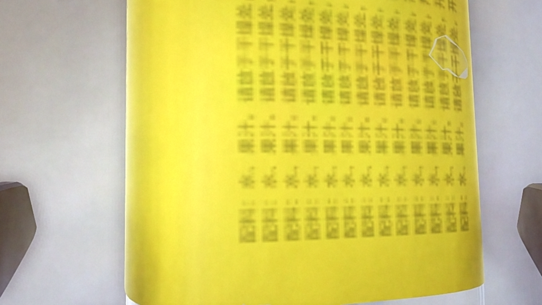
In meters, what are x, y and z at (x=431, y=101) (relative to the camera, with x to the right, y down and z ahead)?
(0.023, -0.007, 0.066)

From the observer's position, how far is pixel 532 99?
146 millimetres

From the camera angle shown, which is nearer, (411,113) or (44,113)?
(411,113)

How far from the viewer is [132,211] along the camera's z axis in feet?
0.211

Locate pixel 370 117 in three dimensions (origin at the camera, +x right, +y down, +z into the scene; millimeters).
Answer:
(13, -5, 62)

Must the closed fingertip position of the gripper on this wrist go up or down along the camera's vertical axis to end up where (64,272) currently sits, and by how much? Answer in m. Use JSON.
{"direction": "down", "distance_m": 0.017}

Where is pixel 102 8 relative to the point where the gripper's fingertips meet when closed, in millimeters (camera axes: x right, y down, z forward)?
(-40, -43, 33)

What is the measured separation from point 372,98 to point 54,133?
0.074 metres

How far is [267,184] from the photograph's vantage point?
57mm

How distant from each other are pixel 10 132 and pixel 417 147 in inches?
3.36

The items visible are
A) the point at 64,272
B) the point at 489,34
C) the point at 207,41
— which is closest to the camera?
the point at 207,41

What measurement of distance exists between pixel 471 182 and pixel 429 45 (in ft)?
0.069

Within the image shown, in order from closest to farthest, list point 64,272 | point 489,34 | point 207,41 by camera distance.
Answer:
point 207,41 < point 64,272 < point 489,34

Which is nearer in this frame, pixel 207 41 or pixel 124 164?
pixel 207 41

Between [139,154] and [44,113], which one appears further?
[44,113]

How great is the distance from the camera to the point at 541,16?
150mm

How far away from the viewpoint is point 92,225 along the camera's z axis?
0.104 meters

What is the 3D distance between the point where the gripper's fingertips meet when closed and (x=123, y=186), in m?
0.047

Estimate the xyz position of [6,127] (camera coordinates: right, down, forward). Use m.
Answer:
(-0.057, -0.005, 0.101)

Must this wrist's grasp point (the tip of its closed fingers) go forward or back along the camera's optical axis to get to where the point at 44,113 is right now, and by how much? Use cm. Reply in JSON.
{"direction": "forward", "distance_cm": 2.8}

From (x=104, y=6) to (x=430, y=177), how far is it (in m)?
0.085

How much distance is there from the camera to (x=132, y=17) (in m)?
0.067

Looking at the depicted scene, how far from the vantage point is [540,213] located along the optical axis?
71 mm

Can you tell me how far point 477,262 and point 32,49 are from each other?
0.324 feet

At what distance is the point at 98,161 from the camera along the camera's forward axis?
10.6 centimetres

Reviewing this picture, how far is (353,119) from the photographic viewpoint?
0.061 metres
